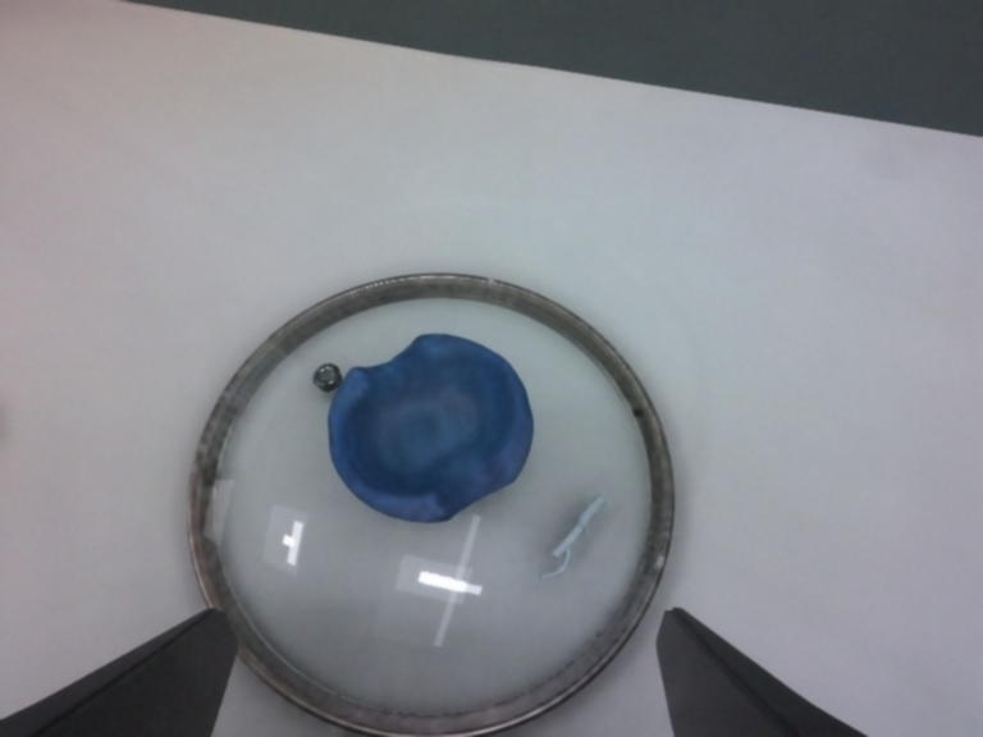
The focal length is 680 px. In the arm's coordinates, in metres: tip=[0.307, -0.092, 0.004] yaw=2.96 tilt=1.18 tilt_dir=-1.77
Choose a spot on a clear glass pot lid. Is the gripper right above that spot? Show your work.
Clear glass pot lid: pixel (519, 512)
Spot straight below the gripper: (455, 671)
Error right in the picture: about 0.019 m
Error up in the picture: about 0.047 m
Picture right, in the arm's axes = (cos(yaw), sin(yaw)) = (cos(2.96), sin(2.96)) = (-0.984, 0.181)
Picture up, in the arm's axes = (-sin(yaw), cos(yaw)) = (-0.181, -0.984)
Move = error right * picture right + error up * picture up = 0.019 * (-0.984, 0.181) + 0.047 * (-0.181, -0.984) = (-0.027, -0.043) m
Target = tip + move = (0.307, -0.092) + (-0.027, -0.043) = (0.280, -0.135) m
Distance to move = sqrt((-0.027)^2 + (-0.043)^2) = 0.051 m
Lined up (within 0.02 m)? 0.051 >= 0.02, so no
